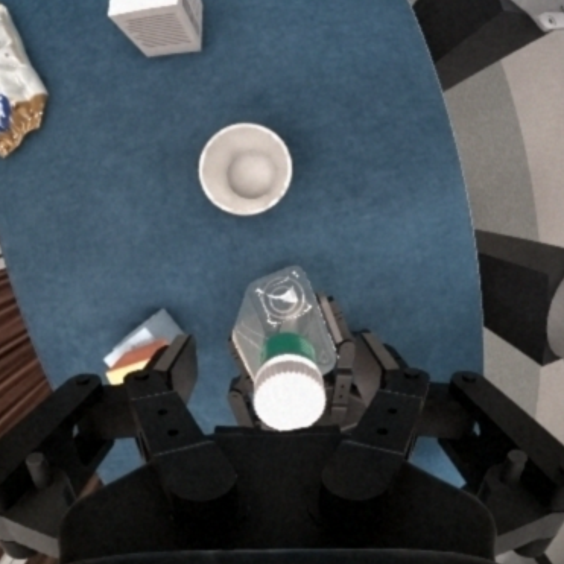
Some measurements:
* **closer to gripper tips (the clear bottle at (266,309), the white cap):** The white cap.
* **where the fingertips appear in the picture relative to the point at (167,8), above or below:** Below.
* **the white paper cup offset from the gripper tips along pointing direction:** 23 centimetres.
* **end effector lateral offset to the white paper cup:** Left 3 centimetres.
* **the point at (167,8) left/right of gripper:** Left.
